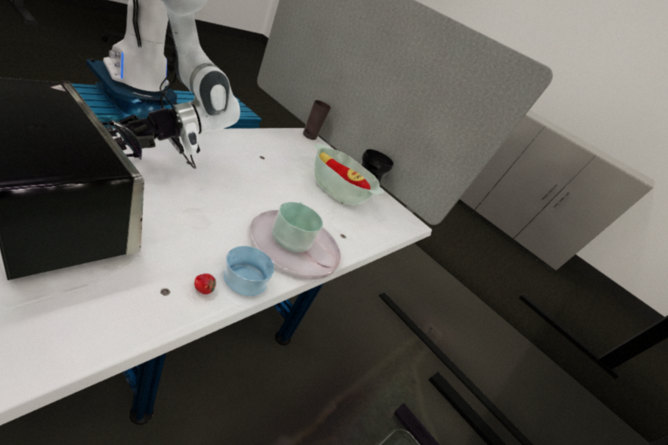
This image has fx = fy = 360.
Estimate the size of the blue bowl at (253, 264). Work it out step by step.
Physical span ≈ 10.5 cm
Opposite edges: (225, 260), (268, 281)
Span in pixels = sqrt((268 - 225)^2 + (281 - 260)^2) = 48 px
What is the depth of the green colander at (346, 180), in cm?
126.0
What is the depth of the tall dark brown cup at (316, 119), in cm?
150.5
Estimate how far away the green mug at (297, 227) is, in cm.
96.0
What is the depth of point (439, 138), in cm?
132.8
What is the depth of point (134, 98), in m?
1.134
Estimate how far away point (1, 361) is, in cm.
55.8
